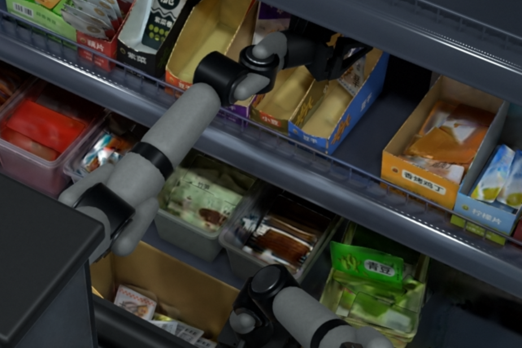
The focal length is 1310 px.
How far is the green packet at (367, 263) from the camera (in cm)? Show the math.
Actual size ~ 12.4 cm
Edges: (331, 253), (402, 273)
Size in the image = sqrt((402 - 331)**2 + (273 - 253)**2) = 74 px
Distance from the camera = focal length * actual size / size in the image = 1310 * 12.4 / 74 = 219.5 cm
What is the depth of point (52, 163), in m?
2.301
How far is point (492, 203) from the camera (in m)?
1.877
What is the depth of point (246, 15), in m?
2.064
